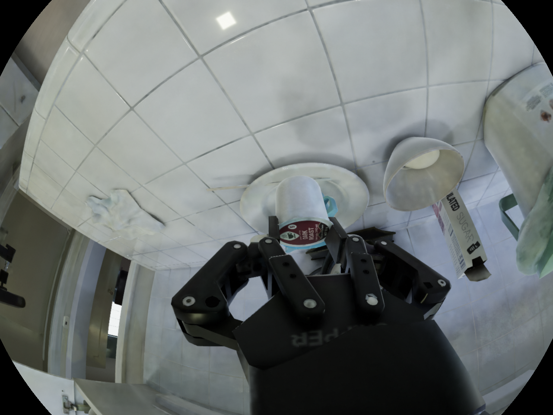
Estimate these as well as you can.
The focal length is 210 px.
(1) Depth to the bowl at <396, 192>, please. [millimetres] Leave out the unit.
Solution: 279
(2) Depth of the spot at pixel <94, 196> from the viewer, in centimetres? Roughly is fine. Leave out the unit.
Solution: 33
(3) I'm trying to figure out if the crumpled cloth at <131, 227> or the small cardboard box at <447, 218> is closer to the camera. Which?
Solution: small cardboard box
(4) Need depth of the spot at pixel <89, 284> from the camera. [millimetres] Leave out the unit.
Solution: 1040
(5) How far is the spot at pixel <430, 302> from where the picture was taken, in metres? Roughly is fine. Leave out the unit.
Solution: 0.08
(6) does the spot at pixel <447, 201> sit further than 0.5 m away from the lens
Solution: No
